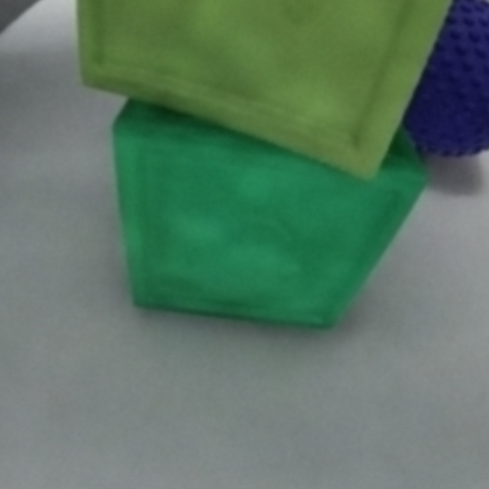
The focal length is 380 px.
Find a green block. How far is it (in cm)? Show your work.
Location: (303, 251)
Edge pixels: (119, 204), (398, 230)
Apparent size = √((398 - 119)² + (230 - 204)²) = 280 px
Real size ≈ 5.3 cm
Depth = focal length × real size / apparent size = 380 × 5.3 / 280 = 7.2 cm
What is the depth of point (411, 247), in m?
0.128
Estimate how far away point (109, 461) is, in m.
0.070
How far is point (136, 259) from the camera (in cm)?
7.8
